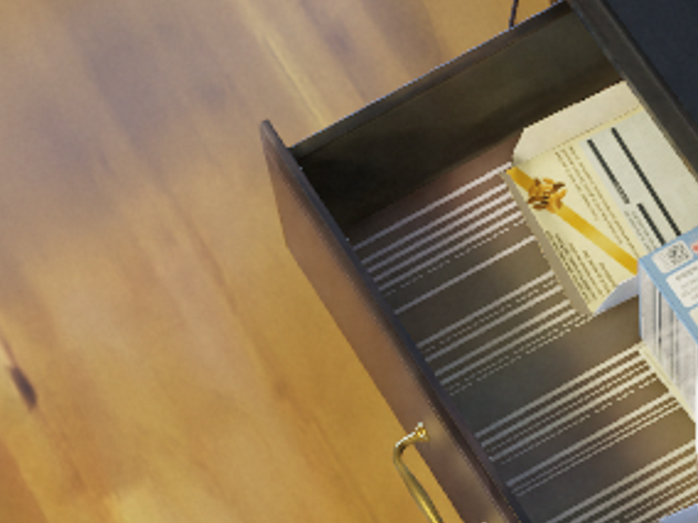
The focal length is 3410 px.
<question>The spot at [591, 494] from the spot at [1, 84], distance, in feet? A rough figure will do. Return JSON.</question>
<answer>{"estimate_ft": 5}</answer>
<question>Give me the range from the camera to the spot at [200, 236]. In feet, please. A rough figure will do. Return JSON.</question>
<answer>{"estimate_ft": 13}</answer>
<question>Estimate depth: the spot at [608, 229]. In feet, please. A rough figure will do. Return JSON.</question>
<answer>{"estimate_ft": 9}</answer>
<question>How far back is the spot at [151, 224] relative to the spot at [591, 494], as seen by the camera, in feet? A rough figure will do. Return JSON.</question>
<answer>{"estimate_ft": 4}</answer>
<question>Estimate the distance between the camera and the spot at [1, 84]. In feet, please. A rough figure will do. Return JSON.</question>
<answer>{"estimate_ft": 13}</answer>
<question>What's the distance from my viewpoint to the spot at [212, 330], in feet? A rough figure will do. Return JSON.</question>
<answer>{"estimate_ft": 13}</answer>
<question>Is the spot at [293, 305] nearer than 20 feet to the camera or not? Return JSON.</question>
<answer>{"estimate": true}</answer>
